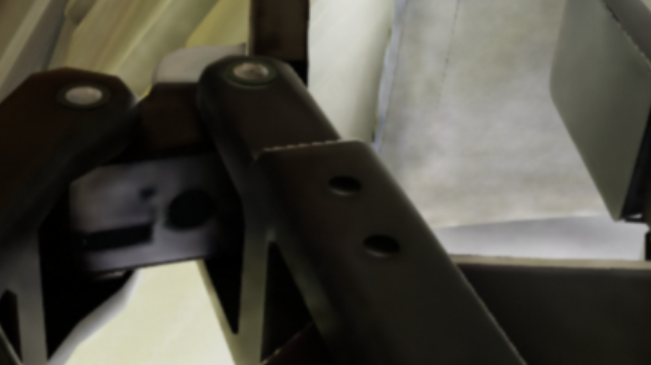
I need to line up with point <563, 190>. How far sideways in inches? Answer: Right: 1.7 inches.
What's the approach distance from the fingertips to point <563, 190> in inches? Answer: 1.7 inches.
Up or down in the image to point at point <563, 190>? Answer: Down.
